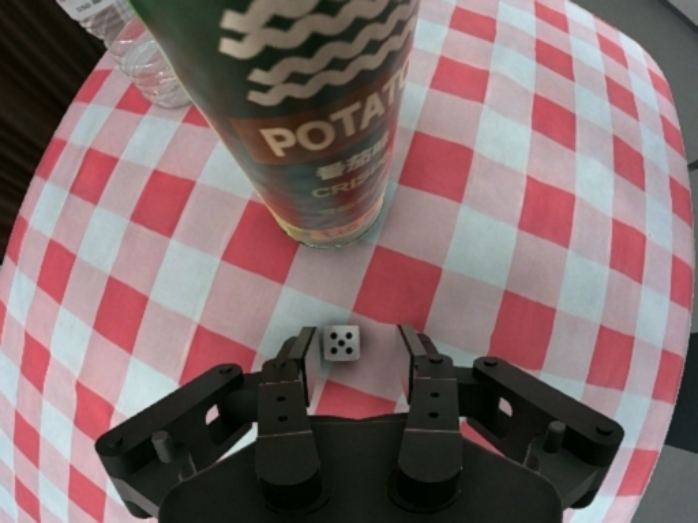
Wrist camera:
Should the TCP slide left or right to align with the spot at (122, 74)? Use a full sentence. Measured against the claw, the spot at (122, 74) lies left.
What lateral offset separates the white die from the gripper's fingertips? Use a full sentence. The lateral shift required before the jaws line up with the white die is 0.4 cm left.
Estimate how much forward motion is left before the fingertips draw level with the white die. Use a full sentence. Counting only the direction the gripper points, the white die is ahead of the jaw tips by 0.9 cm.
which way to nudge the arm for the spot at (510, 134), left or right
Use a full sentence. To grasp the spot at (510, 134), the jaws have to slide right.
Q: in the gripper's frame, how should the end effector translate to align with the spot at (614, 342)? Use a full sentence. To aim the arm at the spot at (614, 342), jog it 17.8 cm right and 1.9 cm down.
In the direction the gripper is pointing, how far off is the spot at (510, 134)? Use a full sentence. Along the tool axis, the spot at (510, 134) sits beyond the tool tip by 7.4 cm.
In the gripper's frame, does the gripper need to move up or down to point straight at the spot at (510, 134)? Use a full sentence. In the end effector's frame, the vertical direction toward the spot at (510, 134) is up.
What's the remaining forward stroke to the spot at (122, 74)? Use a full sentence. Moving straight along its axis, the tool tip reaches the level of the spot at (122, 74) after 9.7 cm.
